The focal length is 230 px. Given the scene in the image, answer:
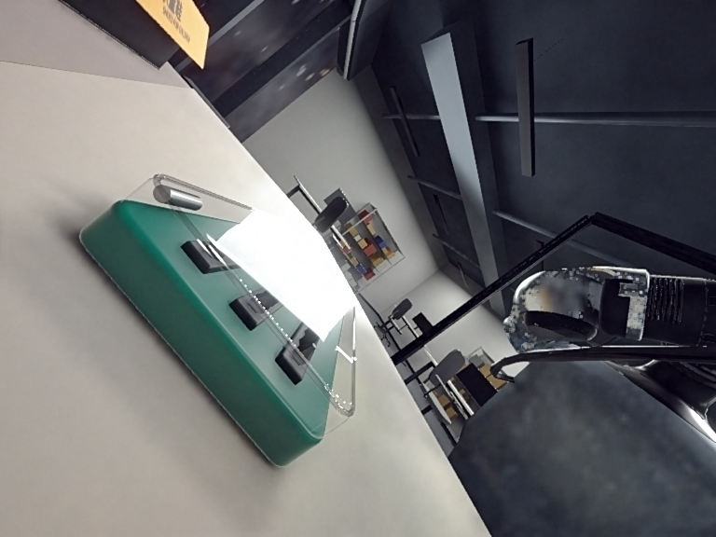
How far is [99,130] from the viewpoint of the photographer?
108 mm

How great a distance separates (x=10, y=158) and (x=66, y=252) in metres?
0.03

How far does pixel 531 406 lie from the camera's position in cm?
33.3

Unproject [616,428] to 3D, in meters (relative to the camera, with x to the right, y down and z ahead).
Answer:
(0.309, 0.191, 0.276)

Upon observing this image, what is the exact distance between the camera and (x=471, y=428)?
1.227ft

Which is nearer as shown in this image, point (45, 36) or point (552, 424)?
point (45, 36)

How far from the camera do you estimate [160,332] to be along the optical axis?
6.7 cm

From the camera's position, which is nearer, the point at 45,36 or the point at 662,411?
the point at 45,36

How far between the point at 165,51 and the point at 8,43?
25.6 centimetres

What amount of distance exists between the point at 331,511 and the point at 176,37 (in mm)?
386

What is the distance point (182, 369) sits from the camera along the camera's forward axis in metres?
0.07

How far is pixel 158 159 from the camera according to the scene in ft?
0.46

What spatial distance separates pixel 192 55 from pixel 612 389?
0.66 m

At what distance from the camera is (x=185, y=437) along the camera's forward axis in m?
0.06

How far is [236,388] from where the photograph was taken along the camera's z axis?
2.72 inches

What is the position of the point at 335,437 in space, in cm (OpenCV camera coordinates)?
(-1.1, 8.1, 11.1)
